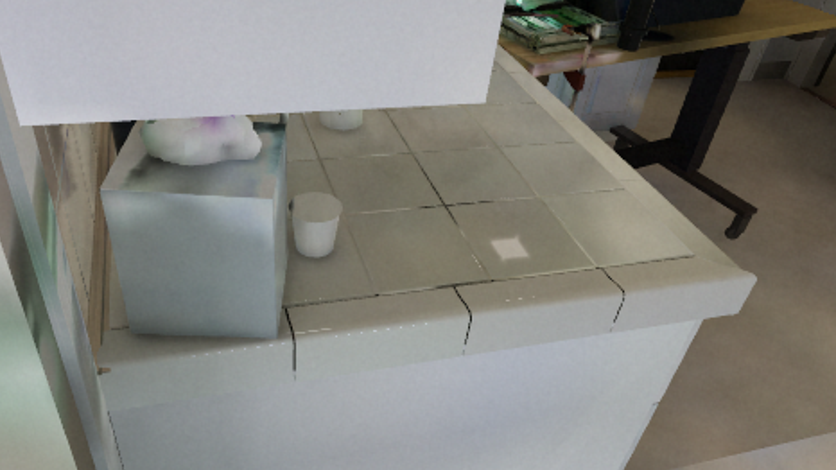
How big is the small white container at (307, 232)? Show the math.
Real size ≈ 6.1 cm
Edge pixels: (315, 192), (315, 256)
Apparent size = 256 − 192 = 64 px
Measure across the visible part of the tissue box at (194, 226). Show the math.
Real size ≈ 14.0 cm
Edge pixels: (108, 226), (287, 226)
Apparent size = 287 − 108 = 179 px
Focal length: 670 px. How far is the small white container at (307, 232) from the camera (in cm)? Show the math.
Distance = focal length × real size ÷ apparent size = 670 × 6.1 ÷ 64 = 63.9 cm
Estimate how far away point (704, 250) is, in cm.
69.7
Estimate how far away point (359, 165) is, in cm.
77.3
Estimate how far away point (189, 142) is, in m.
0.470
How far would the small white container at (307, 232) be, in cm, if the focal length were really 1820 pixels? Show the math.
Distance = focal length × real size ÷ apparent size = 1820 × 6.1 ÷ 64 = 173.5 cm
